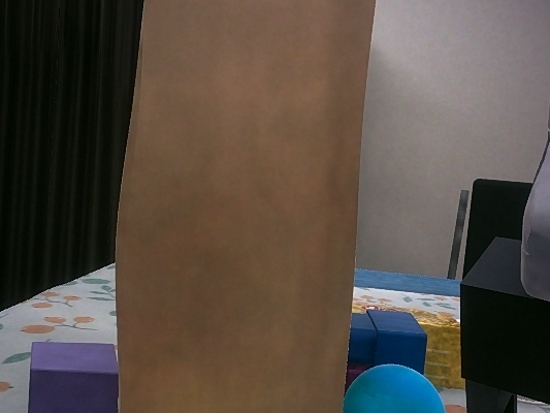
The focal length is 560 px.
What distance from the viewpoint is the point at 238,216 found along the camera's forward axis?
261 millimetres

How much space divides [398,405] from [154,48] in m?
0.230

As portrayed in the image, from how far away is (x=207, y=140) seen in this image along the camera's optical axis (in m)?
0.257

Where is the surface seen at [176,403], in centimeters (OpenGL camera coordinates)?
(-4.7, -9.5, -27.3)

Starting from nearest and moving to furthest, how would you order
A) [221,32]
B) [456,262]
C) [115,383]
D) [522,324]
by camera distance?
[522,324], [221,32], [115,383], [456,262]

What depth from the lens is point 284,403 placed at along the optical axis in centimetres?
27.3

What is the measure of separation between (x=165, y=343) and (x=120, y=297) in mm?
30

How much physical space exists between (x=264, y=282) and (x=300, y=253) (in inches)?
0.86

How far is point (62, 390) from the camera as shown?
33.3cm

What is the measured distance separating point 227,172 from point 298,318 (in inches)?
3.04

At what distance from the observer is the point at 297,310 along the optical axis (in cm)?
26.9

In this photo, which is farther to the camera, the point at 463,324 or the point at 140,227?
the point at 140,227

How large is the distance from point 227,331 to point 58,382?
0.425 ft

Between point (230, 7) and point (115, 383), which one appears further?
point (115, 383)

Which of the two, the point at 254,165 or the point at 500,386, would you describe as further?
the point at 254,165

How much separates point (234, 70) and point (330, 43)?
47 millimetres

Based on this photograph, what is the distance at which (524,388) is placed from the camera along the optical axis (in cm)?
12.1

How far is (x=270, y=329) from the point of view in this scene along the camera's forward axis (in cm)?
26.9

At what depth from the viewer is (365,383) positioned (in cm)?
33.4

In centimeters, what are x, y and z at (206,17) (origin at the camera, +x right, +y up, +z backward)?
(-3.1, 8.6, -25.6)

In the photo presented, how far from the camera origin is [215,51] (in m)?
0.256

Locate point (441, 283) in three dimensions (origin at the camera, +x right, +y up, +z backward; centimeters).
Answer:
(27.1, -12.5, -91.5)

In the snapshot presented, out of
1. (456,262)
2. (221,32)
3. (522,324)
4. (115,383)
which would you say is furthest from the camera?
(456,262)
